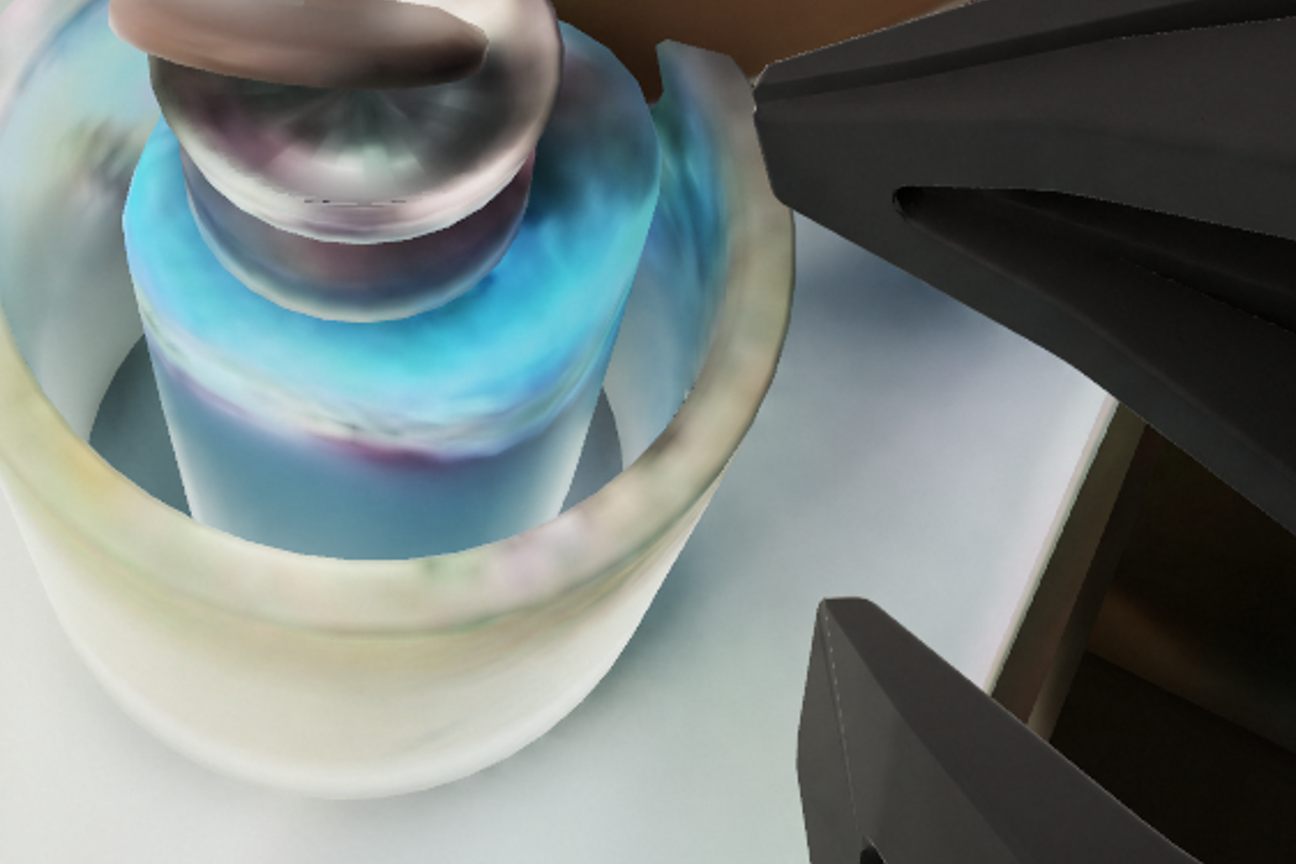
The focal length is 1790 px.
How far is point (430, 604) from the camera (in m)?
0.169
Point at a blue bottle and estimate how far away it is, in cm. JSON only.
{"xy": [443, 180], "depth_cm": 15.7}
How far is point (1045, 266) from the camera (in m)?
0.170
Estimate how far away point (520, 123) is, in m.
0.159
